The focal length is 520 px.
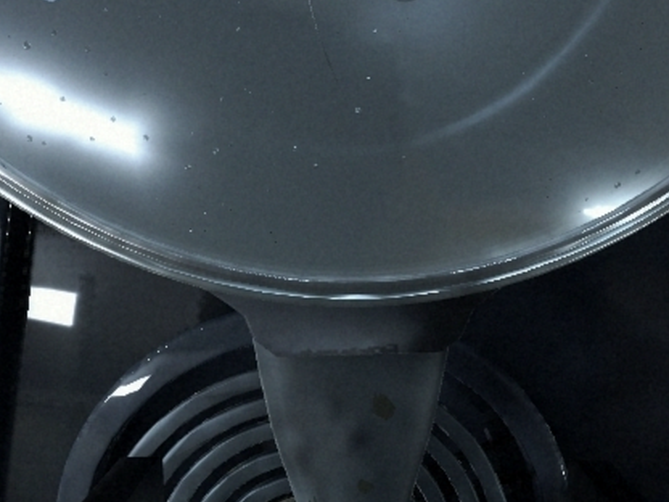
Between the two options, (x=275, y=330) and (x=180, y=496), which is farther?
(x=180, y=496)

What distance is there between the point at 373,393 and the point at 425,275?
3.8 cm

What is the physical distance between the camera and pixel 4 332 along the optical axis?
0.210 metres

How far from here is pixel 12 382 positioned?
22.1 cm

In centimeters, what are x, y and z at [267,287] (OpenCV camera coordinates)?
(-1.6, 0.8, 12.5)

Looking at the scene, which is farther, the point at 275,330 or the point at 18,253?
the point at 18,253

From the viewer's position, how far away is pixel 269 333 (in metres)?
0.135

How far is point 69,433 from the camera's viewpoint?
228 millimetres

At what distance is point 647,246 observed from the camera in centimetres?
20.5

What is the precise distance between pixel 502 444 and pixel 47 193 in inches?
8.00

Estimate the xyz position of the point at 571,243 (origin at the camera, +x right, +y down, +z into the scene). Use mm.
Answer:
(56, -2, 122)

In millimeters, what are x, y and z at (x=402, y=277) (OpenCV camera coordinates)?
(16, 6, 124)

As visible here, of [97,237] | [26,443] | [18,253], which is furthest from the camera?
[26,443]

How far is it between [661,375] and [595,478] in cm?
16.0

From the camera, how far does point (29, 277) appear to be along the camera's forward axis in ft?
0.696

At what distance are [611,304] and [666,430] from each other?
65 millimetres

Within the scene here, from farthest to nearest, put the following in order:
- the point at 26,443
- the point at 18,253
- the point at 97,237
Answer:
the point at 26,443 → the point at 18,253 → the point at 97,237

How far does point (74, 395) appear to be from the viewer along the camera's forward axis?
0.224m

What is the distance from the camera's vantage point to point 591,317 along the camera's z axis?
0.698 feet

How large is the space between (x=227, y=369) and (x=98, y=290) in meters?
0.064

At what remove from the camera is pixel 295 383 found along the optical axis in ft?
0.460
